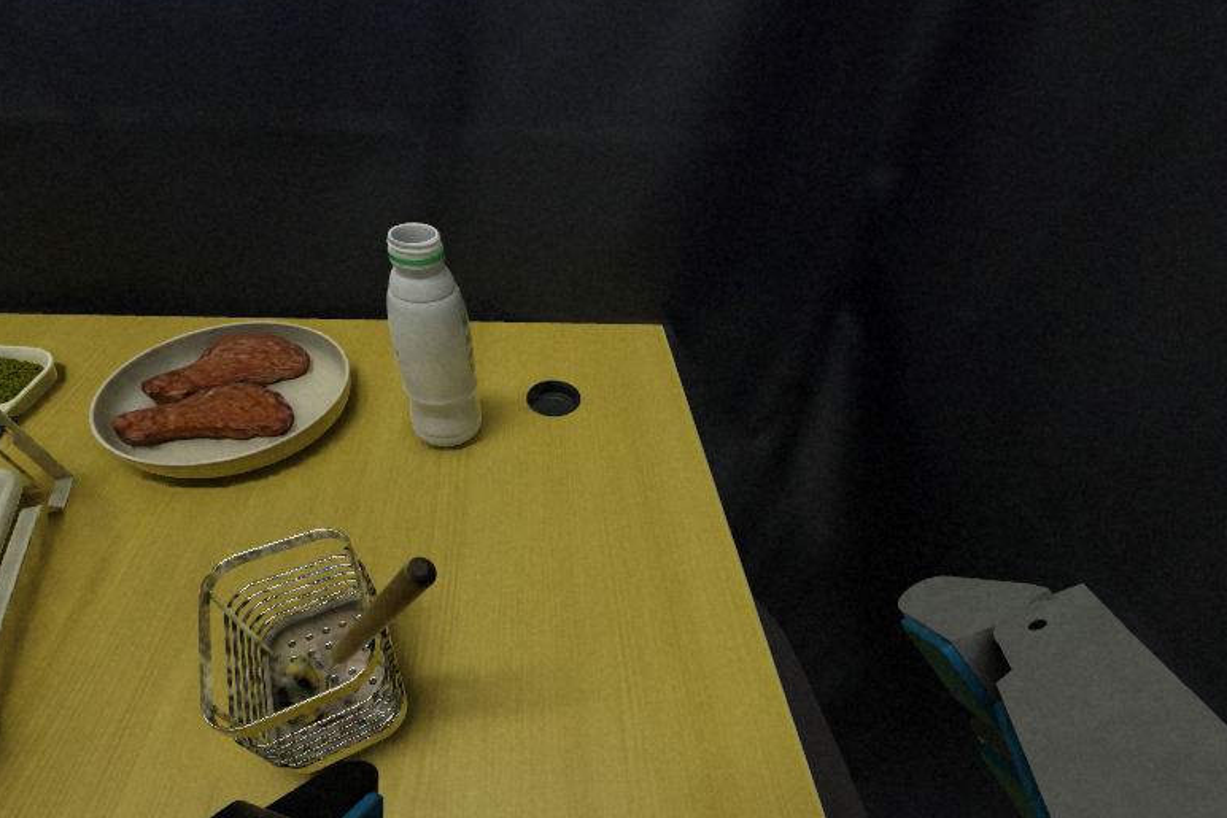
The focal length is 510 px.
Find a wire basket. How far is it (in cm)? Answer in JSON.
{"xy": [348, 704], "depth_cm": 32.3}
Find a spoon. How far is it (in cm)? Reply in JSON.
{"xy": [312, 679], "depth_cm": 31.0}
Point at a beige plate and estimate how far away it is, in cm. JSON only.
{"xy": [326, 388], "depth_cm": 53.1}
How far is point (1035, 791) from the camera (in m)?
0.067
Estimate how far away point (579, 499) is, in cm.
46.8
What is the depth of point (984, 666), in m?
0.099
